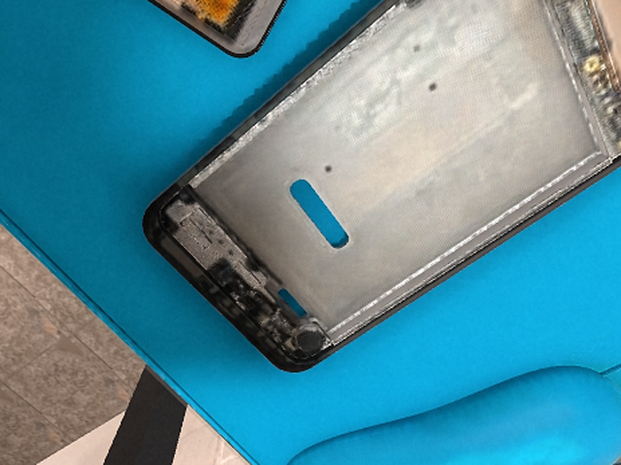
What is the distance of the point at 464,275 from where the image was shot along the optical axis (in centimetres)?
14.3

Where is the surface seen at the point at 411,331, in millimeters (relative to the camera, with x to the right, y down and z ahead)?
(33, 34, 149)

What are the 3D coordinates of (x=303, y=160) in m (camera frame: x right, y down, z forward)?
(-0.002, -0.019, 0.121)

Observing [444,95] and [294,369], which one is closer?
[444,95]

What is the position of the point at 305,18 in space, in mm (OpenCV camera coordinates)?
(-2, -52, 114)

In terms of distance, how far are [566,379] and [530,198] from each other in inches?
2.69

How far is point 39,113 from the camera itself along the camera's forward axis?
4.58 inches

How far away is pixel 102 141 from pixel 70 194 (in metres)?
0.019

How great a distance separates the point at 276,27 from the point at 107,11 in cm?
4.1

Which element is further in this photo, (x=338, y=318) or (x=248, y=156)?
(x=338, y=318)

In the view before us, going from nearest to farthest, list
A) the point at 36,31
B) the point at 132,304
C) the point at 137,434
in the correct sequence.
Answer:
the point at 36,31
the point at 132,304
the point at 137,434

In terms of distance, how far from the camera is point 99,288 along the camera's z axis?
0.443 ft

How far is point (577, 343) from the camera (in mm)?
155

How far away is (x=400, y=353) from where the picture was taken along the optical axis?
0.152m

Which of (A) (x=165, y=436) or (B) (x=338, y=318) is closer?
(B) (x=338, y=318)

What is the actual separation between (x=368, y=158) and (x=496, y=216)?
0.139ft

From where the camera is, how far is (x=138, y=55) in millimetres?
114

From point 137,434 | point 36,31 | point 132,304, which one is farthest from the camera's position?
point 137,434

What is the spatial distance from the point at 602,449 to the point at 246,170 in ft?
0.516

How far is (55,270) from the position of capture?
13.0 centimetres

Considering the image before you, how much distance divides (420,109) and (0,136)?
112 millimetres

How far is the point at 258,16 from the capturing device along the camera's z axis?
0.111 meters

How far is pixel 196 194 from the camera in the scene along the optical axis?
4.80 inches
